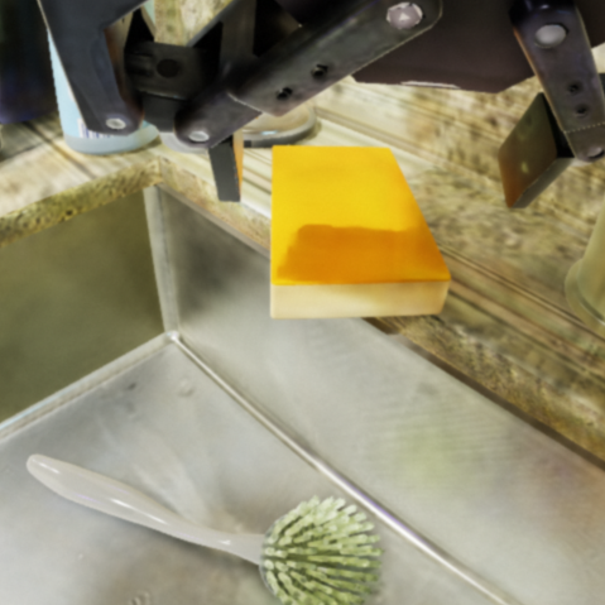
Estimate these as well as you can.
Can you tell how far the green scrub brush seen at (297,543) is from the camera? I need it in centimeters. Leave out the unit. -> 26.4
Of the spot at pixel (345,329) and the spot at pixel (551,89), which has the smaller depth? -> spot at pixel (551,89)
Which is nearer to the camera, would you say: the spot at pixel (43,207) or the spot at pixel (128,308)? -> spot at pixel (43,207)
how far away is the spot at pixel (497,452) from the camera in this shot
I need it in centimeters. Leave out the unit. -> 20.2
